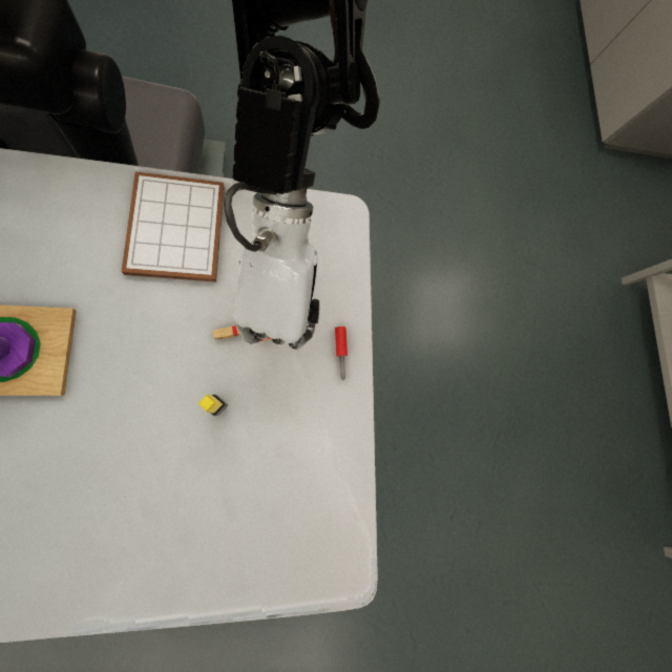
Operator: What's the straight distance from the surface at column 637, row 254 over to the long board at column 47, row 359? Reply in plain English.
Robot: 200 cm
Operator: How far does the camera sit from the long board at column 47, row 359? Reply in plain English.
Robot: The camera is 47 cm from the long board at column 47, row 359.
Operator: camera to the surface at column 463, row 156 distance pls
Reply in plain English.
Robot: The surface at column 463, row 156 sits about 152 cm away.
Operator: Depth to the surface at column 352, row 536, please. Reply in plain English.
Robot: Depth: 50 cm.
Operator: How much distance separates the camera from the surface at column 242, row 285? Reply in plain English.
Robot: Somewhere near 39 cm.
